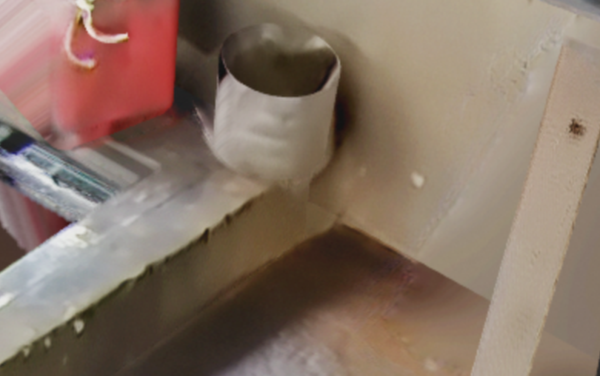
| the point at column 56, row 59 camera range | 2.82 meters |
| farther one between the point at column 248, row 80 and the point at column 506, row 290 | the point at column 248, row 80 |
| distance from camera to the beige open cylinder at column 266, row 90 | 3.00 meters |
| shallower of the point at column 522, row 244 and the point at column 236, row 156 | the point at column 522, row 244 |
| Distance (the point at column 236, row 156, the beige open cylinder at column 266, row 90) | 0.15 meters |
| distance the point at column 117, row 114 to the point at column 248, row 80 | 0.19 meters |
